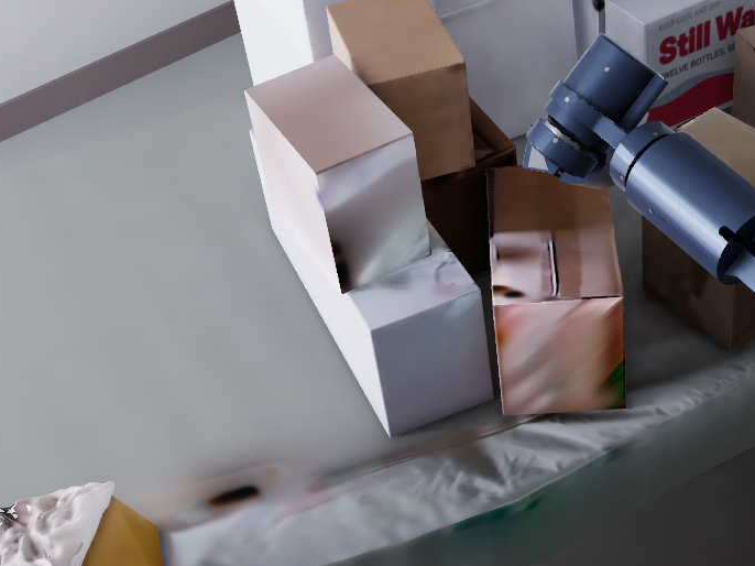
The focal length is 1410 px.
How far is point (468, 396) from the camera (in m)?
1.55
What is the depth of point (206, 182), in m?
1.97
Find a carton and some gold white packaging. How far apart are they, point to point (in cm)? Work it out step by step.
Carton: at (556, 279), depth ≈ 146.2 cm
Gold white packaging: at (37, 556), depth ≈ 136.4 cm
Difference in the image plane ≈ 58.0 cm
Depth difference = 146.2 - 136.4 = 9.8 cm
Straight-line distance = sqrt(difference in the image plane^2 + depth difference^2) = sqrt(58.0^2 + 9.8^2) = 58.8 cm
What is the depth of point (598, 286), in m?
1.44
